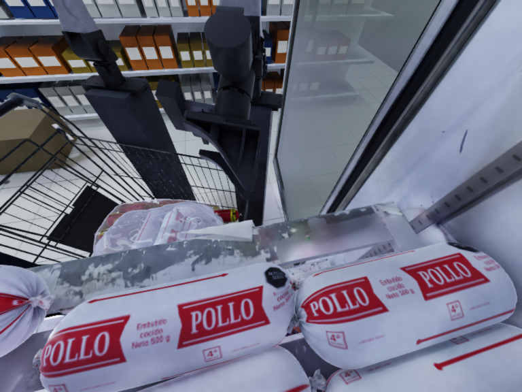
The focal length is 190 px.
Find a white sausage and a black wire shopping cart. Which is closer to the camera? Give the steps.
White sausage: pixel (83, 350), depth ≈ 12.1 cm
Black wire shopping cart: pixel (19, 100), depth ≈ 67.5 cm
Comparison: 12.1 < 67.5
Closer to the camera: white sausage
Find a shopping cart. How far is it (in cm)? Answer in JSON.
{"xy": [89, 211], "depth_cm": 79.8}
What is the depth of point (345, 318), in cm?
13.4
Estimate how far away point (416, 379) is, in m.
0.13
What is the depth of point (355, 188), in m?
0.39
